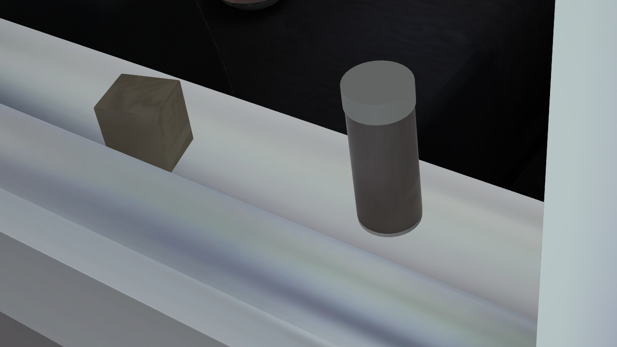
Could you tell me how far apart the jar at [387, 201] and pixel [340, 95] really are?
About 3.1 ft apart.

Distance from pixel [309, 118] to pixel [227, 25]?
It's about 1.1 ft.

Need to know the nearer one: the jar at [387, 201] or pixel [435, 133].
That's the jar at [387, 201].

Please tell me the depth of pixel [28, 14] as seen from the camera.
Estimated at 4.5 ft.

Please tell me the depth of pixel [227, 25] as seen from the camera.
5.9 ft or so.

